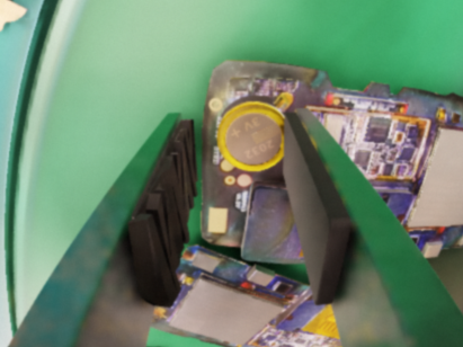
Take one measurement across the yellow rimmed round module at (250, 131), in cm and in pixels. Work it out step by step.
True size ≈ 2.1 cm
Endpoints: (250, 101), (250, 171)
Apparent size = 171 − 101 = 70 px
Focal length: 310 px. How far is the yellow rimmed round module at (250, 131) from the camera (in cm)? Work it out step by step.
Depth = focal length × true size / apparent size = 310 × 2.1 / 70 = 9.3 cm
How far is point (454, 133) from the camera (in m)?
0.089
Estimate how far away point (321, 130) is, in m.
0.068
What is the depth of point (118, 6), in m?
0.081
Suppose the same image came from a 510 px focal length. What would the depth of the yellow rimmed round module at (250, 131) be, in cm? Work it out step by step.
Depth = focal length × true size / apparent size = 510 × 2.1 / 70 = 15.3 cm
